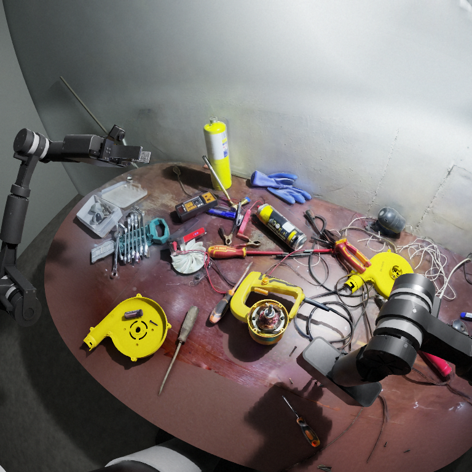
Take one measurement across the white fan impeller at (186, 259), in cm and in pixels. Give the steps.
Actual size ≈ 10.4 cm
Edge pixels: (174, 267), (206, 248)
Apparent size = √((206 − 174)² + (267 − 248)²) = 37 px
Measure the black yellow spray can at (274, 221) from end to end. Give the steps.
Actual size ≈ 18.3 cm
Edge pixels: (257, 206), (303, 245)
Apparent size = √((303 − 257)² + (245 − 206)²) = 60 px
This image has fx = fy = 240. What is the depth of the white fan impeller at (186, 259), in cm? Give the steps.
Distance = focal length × actual size / apparent size = 240 × 10.4 / 37 = 67.5 cm
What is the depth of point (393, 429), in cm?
32.3
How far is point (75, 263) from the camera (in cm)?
68.0
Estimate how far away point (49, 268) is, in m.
0.676
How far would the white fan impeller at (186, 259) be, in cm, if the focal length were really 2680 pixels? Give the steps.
Distance = focal length × actual size / apparent size = 2680 × 10.4 / 37 = 753.3 cm
